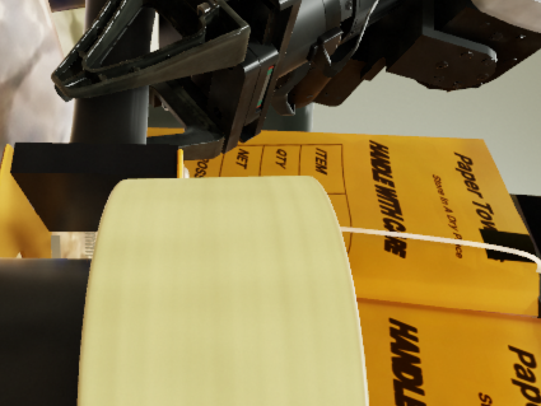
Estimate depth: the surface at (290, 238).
96 millimeters
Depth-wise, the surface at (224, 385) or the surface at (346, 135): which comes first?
The surface at (224, 385)
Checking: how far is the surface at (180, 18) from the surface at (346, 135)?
1139 millimeters
